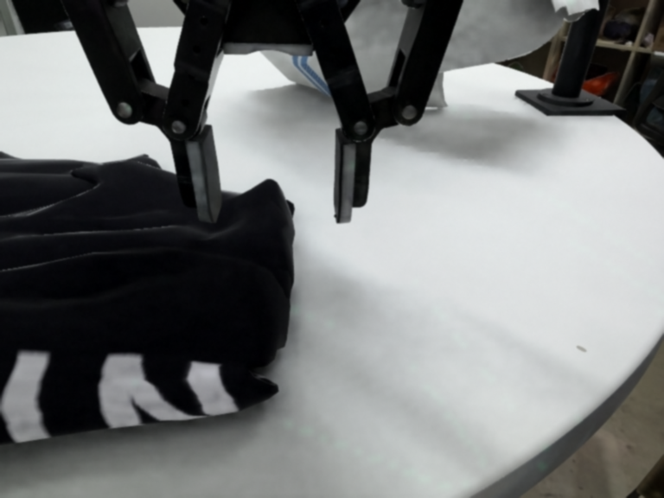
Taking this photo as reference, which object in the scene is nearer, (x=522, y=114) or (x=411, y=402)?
(x=411, y=402)

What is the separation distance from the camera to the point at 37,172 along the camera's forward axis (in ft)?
0.90

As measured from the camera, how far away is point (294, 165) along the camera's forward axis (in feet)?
1.14

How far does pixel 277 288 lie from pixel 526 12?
0.943 feet

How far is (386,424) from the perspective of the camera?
164 millimetres

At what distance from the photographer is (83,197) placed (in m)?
0.24

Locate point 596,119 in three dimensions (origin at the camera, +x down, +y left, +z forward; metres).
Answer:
(-0.127, -0.259, 0.462)

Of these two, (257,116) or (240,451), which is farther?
(257,116)

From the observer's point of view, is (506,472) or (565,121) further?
(565,121)

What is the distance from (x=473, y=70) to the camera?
0.62m

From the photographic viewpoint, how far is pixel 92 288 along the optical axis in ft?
0.59

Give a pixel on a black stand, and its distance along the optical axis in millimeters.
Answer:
(573, 60), 465 millimeters

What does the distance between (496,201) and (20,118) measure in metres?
0.41

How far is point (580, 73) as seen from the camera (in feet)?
1.54

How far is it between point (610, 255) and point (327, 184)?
0.576ft

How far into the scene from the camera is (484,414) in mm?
169

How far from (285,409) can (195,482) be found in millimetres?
37

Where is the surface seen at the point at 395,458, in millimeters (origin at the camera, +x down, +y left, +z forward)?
(68, -21, 154)
